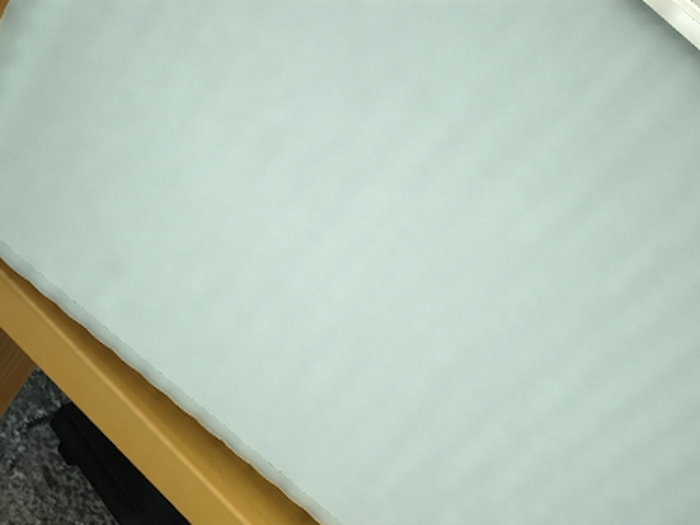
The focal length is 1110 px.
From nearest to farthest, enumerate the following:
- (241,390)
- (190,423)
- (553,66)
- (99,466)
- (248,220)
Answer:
1. (553,66)
2. (248,220)
3. (241,390)
4. (190,423)
5. (99,466)

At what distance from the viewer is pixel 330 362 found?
9.83 inches

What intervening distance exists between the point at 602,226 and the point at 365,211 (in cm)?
4.8

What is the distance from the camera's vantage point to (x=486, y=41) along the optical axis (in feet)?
0.658

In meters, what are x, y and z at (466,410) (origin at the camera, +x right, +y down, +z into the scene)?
(0.025, 0.032, 0.242)

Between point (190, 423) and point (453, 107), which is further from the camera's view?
point (190, 423)

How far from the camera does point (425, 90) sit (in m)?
0.209

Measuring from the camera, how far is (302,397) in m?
0.258

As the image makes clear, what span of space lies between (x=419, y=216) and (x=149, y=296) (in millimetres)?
74

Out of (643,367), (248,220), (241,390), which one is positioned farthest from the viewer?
(241,390)

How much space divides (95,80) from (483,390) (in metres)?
0.106

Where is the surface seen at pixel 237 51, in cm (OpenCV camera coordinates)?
(-2.2, -4.2, 22.1)

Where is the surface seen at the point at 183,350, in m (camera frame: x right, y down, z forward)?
(-0.040, 0.021, 0.265)

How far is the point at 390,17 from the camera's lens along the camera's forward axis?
0.205 meters

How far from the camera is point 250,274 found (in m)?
0.246

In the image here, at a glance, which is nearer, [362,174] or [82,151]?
[362,174]

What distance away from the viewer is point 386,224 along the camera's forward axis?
0.743ft

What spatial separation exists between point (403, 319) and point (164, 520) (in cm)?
81.6

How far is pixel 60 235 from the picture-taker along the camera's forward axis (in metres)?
0.263

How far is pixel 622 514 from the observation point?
0.784 feet

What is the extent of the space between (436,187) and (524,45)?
3.4 cm

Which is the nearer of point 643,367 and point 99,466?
point 643,367
